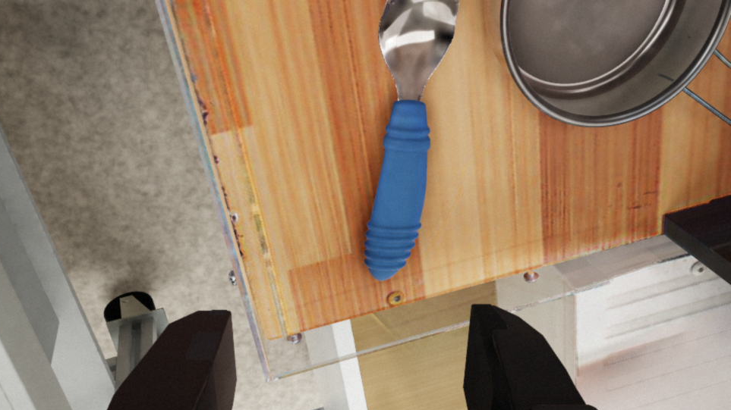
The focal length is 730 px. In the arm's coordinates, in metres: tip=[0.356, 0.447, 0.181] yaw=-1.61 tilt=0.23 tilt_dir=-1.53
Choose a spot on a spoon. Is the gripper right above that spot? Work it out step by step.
Spoon: at (414, 24)
Going straight down, the gripper lands at: (264, 124)
Offset right in the image ~ 0.062 m
Offset up in the image ~ 0.036 m
Image right, in the arm's axes = (cos(yaw), sin(yaw)) = (cos(-1.61), sin(-1.61)) = (-0.039, -0.999)
Image up, in the arm's axes = (-sin(yaw), cos(yaw)) = (0.999, -0.039)
Move = offset right * image right + offset up * image up = 0.062 * (-0.039, -0.999) + 0.036 * (0.999, -0.039) = (0.034, -0.063) m
New position = tip + move = (0.356, 0.447) + (0.034, -0.063) = (0.390, 0.384) m
Length of the move = sqrt(0.034**2 + (-0.063)**2) = 0.072 m
Lined up (within 0.02 m)? 0.072 >= 0.02, so no
